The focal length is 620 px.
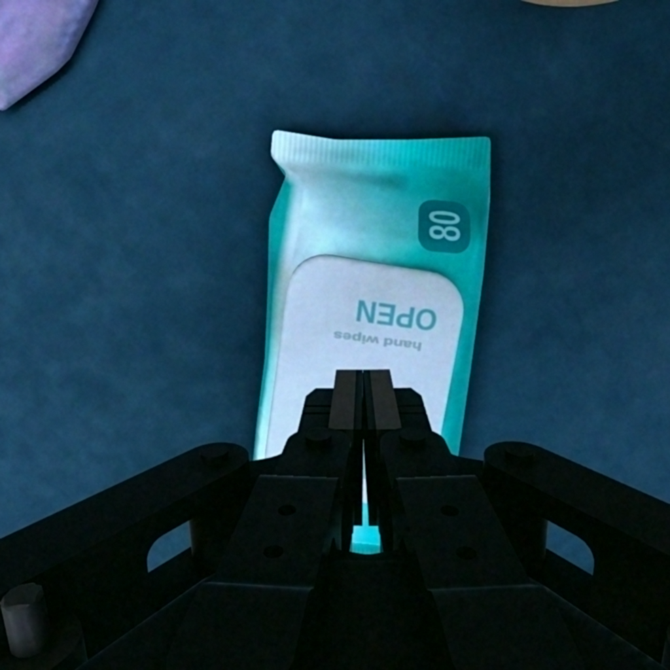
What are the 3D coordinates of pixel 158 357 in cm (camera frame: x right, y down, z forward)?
(-8.7, 1.1, 30.2)

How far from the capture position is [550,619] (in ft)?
0.20

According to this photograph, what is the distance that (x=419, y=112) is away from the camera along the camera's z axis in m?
0.26

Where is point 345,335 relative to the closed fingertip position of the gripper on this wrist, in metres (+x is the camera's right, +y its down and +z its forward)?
(-0.003, -0.020, 0.096)

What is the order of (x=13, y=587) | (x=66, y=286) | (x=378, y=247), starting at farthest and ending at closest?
1. (x=66, y=286)
2. (x=378, y=247)
3. (x=13, y=587)

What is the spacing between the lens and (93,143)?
0.27 meters

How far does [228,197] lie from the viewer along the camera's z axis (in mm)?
278

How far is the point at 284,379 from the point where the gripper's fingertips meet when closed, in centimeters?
10.7

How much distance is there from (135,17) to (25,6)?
0.140 feet

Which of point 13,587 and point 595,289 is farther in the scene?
point 595,289

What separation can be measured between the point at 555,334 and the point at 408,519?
0.753 feet

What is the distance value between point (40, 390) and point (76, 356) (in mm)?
27

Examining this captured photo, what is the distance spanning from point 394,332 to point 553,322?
0.09m

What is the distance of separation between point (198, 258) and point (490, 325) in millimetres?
140

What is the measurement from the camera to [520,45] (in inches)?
10.00

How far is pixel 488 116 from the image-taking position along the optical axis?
26.3 centimetres

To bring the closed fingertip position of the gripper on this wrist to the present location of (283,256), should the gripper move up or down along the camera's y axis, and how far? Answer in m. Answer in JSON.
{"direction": "up", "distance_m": 0.052}

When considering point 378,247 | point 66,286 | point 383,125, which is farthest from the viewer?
point 66,286

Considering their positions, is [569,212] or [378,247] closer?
[378,247]

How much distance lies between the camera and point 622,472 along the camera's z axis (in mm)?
309

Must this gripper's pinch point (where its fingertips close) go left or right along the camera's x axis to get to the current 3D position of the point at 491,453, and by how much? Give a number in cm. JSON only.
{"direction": "right", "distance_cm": 2.0}

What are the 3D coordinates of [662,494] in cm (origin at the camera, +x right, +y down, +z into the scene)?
(16.6, 8.1, 31.2)

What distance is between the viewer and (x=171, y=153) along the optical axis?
0.895 ft

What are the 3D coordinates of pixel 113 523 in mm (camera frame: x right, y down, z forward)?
(-33, 28, 91)

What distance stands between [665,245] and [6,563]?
281mm

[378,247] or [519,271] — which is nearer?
[378,247]

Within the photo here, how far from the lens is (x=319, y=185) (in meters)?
0.25
